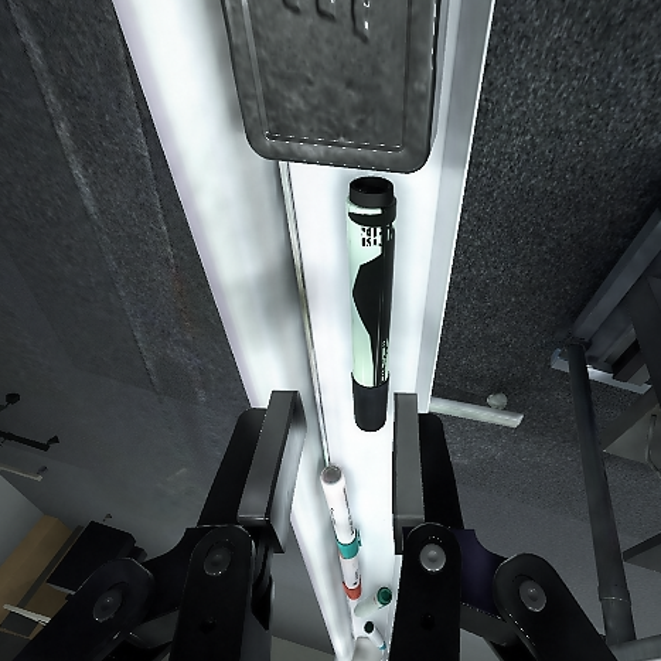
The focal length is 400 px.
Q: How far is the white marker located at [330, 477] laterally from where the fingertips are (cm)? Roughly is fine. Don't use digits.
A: three centimetres to the left
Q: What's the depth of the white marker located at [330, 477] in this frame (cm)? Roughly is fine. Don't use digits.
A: twenty-seven centimetres
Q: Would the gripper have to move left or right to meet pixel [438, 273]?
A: right
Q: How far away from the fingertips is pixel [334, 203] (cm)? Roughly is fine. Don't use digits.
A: eight centimetres
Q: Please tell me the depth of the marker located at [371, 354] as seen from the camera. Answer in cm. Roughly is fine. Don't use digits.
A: seventeen centimetres
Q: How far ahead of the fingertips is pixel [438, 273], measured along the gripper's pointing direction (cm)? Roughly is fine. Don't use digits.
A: six centimetres
